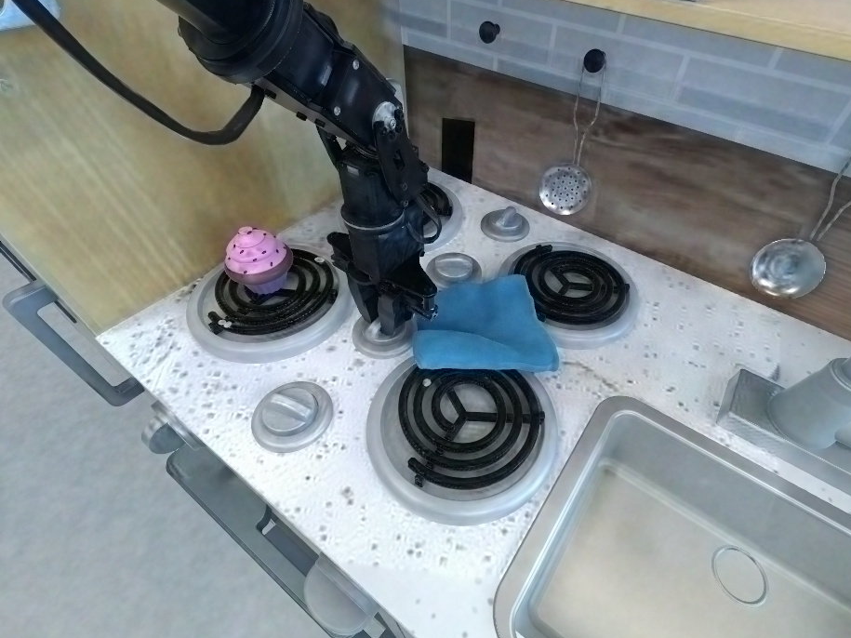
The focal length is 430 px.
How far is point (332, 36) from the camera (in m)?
0.181
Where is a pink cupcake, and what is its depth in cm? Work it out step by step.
Position in the image: (258, 265)
Edges: (244, 284), (273, 235)
Apparent span = sqrt((273 - 244)^2 + (284 - 235)^2) = 57 px
Actual span ≈ 4.4 cm
Distance from the camera = focal length * actual span / apparent span = 430 * 4.4 / 57 = 33.2 cm
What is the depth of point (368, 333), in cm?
33.7
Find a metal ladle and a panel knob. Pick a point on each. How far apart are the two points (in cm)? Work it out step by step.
Metal ladle: at (786, 275), depth ≈ 36.8 cm
Panel knob: at (323, 604), depth ≈ 27.3 cm
Difference in the image plane ≈ 42.6 cm
Depth difference = 36.8 - 27.3 = 9.5 cm
Straight-line distance = sqrt(difference in the image plane^2 + depth difference^2) = sqrt(42.6^2 + 9.5^2) = 43.6 cm
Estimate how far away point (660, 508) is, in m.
0.339
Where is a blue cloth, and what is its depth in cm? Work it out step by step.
Position in the image: (490, 312)
Edges: (414, 319), (541, 324)
Apparent span = sqrt((541 - 414)^2 + (324 - 319)^2) = 127 px
Actual span ≈ 10.9 cm
Distance from the camera = focal length * actual span / apparent span = 430 * 10.9 / 127 = 36.9 cm
